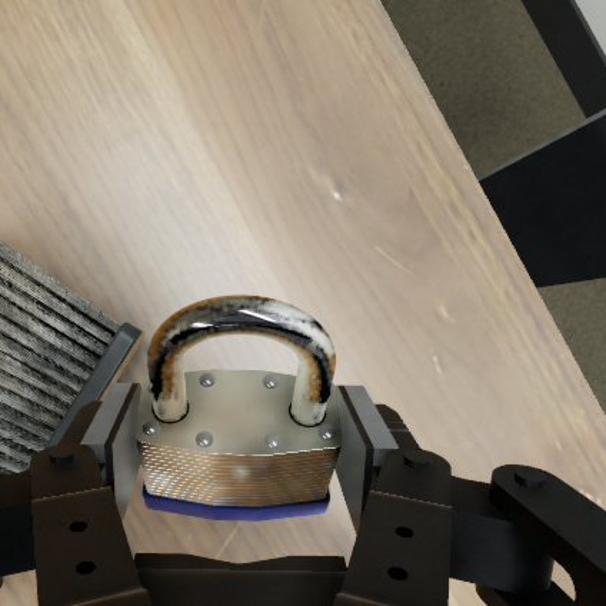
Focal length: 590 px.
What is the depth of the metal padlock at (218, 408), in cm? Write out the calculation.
True size ≈ 4.9 cm
Edge pixels: (138, 408), (338, 408)
Apparent size = 338 − 138 = 200 px
Depth = focal length × true size / apparent size = 590 × 4.9 / 200 = 14.5 cm
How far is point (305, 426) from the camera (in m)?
0.141
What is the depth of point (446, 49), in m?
1.192
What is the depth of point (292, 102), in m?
0.273
